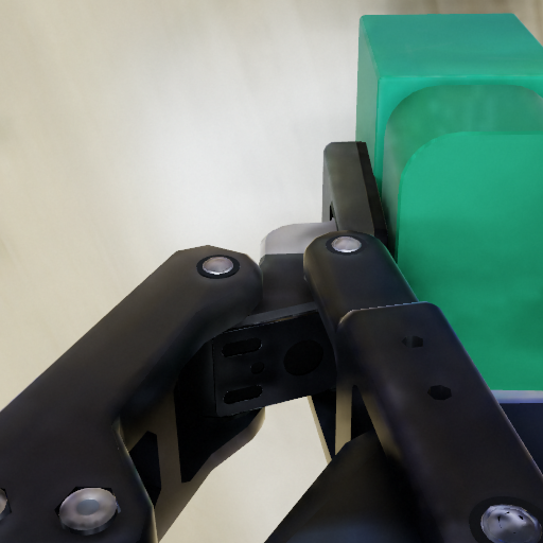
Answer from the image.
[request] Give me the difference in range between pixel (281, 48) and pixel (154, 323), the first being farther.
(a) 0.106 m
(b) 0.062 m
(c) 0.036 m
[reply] a
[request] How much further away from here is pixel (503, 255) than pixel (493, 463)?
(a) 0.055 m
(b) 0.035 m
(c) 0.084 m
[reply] a
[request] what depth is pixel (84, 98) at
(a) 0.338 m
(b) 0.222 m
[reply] b
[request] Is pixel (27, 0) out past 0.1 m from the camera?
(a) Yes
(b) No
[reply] a
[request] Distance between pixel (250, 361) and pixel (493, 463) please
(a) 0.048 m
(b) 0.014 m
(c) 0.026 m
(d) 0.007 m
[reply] a
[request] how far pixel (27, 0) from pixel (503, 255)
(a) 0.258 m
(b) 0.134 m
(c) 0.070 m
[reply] b
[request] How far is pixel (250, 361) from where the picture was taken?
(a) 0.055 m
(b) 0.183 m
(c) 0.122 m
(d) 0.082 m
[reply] c
